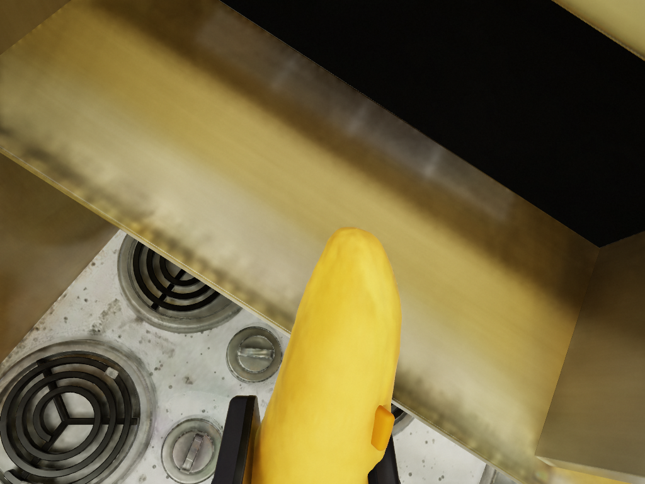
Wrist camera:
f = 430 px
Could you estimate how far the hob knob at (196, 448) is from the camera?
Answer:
0.363 meters
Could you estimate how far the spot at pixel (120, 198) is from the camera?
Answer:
0.191 meters
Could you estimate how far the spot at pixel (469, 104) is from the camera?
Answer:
0.209 meters
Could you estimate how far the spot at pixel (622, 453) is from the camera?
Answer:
0.156 meters
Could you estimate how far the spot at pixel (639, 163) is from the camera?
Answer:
0.188 meters
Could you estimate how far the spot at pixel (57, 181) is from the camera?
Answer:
0.187 meters
